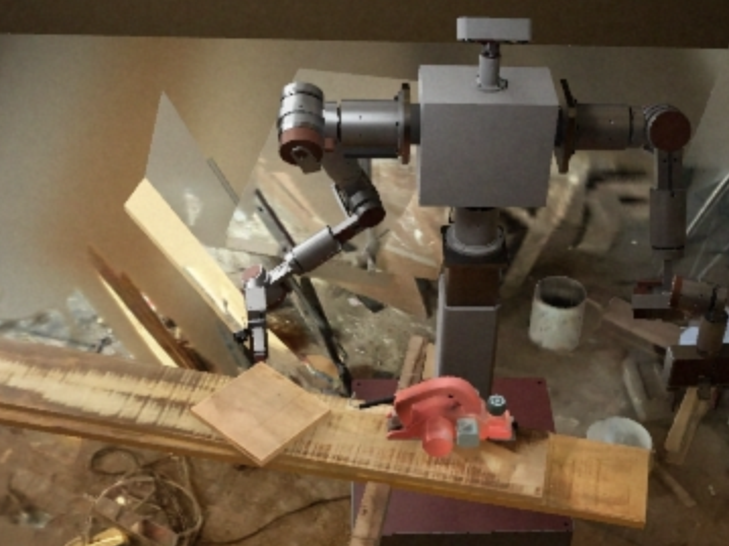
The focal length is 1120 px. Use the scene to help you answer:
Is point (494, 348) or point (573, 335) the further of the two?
point (573, 335)

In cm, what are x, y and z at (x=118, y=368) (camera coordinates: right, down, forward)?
(-54.3, 21.3, 252.4)

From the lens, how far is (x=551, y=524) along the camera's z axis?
2863 mm

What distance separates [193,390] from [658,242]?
106.8cm

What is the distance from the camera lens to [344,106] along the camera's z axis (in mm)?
2388

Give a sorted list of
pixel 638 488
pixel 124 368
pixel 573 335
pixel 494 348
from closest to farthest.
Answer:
pixel 638 488, pixel 124 368, pixel 494 348, pixel 573 335

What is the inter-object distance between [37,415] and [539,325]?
188.7cm

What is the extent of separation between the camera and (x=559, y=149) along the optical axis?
2.44 meters

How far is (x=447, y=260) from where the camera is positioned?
2.58m

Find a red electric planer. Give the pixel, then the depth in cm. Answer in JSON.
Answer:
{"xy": [435, 419], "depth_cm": 229.9}

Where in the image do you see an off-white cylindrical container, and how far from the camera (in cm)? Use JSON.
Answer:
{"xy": [553, 337], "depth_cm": 379.6}

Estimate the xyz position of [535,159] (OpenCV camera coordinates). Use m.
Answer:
(0.367, -0.245, 2.393)

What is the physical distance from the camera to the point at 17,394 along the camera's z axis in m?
2.46

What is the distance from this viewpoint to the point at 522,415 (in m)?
3.18

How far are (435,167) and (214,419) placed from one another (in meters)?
0.71

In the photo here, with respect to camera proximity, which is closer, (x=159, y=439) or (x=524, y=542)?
(x=159, y=439)

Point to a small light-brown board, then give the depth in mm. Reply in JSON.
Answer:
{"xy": [285, 411], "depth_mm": 2393}

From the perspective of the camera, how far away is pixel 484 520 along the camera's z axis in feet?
9.43

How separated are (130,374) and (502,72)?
1.05m

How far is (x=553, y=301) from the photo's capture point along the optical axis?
3.92 meters
